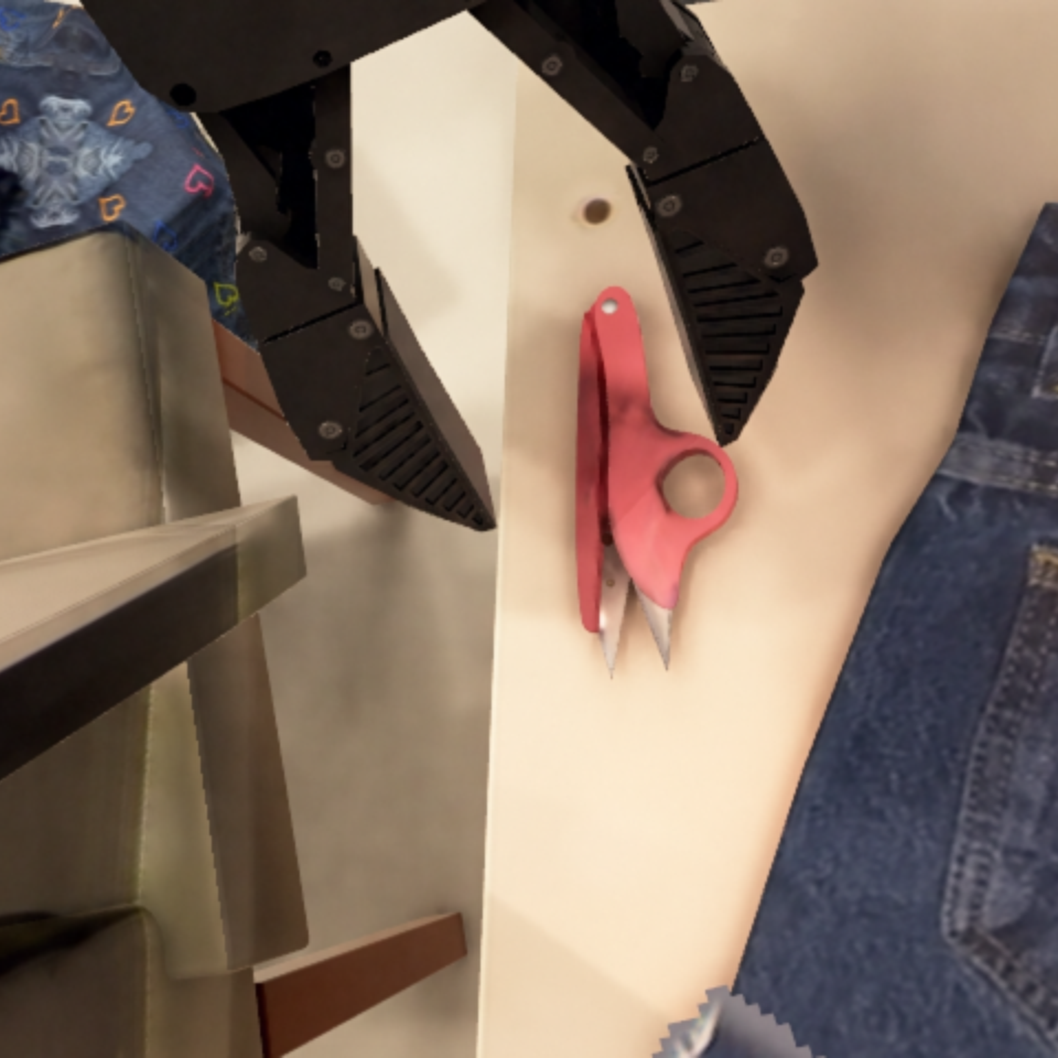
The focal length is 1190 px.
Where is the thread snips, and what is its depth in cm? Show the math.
Location: (629, 497)
Edges: (575, 482), (737, 482)
Size in pixels = 737 - 575 = 162 px
True size ~ 4.6 cm
Depth = focal length * true size / size in pixels = 1190 * 4.6 / 162 = 33.8 cm
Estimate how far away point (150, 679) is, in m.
0.457
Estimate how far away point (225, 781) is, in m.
0.645
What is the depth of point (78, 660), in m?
0.414
